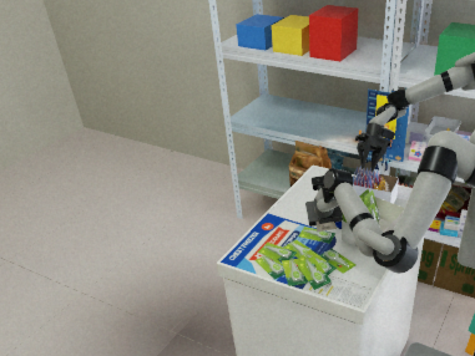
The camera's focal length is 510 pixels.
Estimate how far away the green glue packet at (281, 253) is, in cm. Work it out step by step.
Real size ≈ 10.8 cm
Edge pixels: (262, 247), (292, 257)
Apparent size = √((292 - 262)² + (257 - 247)²) = 32 px
Distance = focal length · real size / apparent size = 510 · 10.8 / 32 = 172.1 cm
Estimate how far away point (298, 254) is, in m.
1.64
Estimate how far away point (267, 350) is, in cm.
178.6
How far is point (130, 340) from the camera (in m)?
2.46
